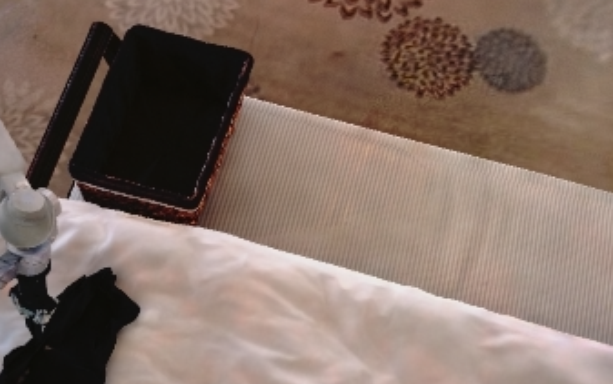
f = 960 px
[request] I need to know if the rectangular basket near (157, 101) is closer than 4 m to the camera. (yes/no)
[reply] Yes
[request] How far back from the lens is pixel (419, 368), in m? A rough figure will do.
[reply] Approximately 2.0 m
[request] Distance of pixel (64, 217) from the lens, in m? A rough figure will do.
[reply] Approximately 2.1 m
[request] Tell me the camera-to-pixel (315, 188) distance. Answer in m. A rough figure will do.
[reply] Approximately 2.4 m
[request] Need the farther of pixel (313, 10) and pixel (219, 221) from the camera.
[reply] Pixel (313, 10)
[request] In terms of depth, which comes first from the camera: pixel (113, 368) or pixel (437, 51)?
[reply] Pixel (113, 368)
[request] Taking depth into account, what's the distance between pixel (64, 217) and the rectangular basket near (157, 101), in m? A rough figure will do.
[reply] Approximately 0.5 m
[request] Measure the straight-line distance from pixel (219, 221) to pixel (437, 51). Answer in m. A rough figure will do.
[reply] Approximately 1.2 m
